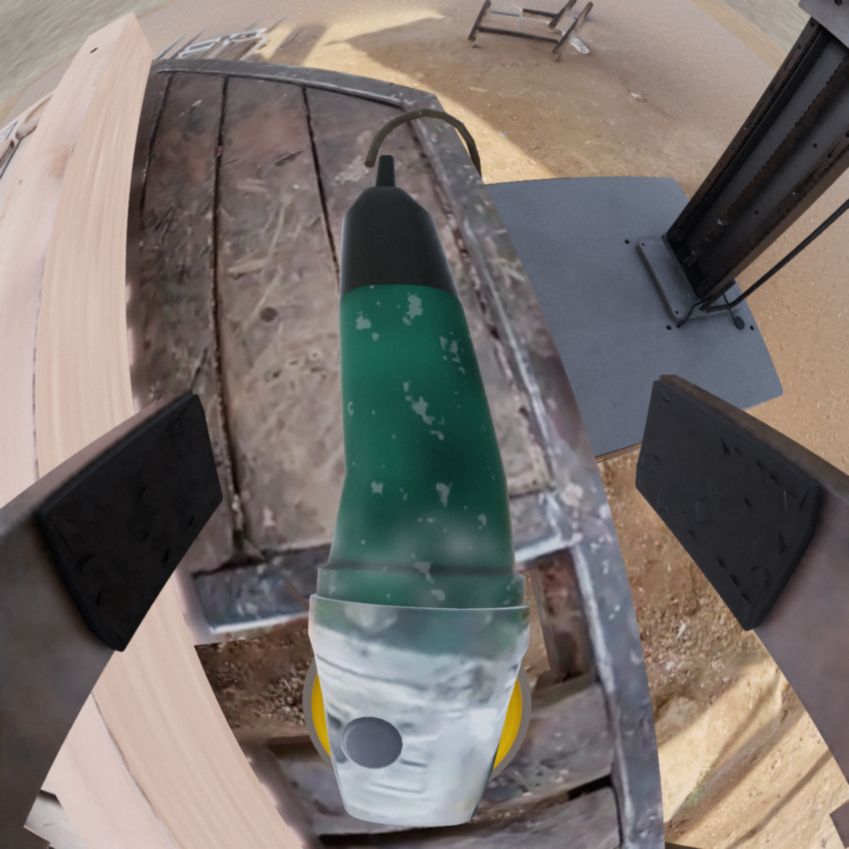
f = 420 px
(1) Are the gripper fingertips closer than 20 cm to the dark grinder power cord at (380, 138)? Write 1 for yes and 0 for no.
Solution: 0
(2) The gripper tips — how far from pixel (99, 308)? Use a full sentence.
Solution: The gap between the jaw tips and pixel (99, 308) is about 23.1 cm.
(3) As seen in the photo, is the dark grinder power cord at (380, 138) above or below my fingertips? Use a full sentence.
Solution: In the photo, the dark grinder power cord at (380, 138) is above the fingertips.
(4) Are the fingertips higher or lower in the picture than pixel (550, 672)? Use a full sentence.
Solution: The fingertips are higher in the picture.
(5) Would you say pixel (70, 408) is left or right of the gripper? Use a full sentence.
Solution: Measured against the claw, pixel (70, 408) lies left.
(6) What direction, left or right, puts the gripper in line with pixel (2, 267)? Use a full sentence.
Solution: Relative to my fingers, pixel (2, 267) is on my left.
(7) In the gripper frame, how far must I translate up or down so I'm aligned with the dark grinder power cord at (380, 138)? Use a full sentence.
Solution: For the arm to point straight at the dark grinder power cord at (380, 138), its up/down shift in gripper coordinates is 11.6 cm up.
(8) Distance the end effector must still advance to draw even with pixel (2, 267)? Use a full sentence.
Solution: In the pointing direction, the distance still to close between the jaws and pixel (2, 267) is 9.7 cm.
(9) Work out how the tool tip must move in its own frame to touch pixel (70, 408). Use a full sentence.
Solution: Using the gripper's own axes, the move from the fingertips to pixel (70, 408) is 16.3 cm left, 1.6 cm down and 6.9 cm forward.
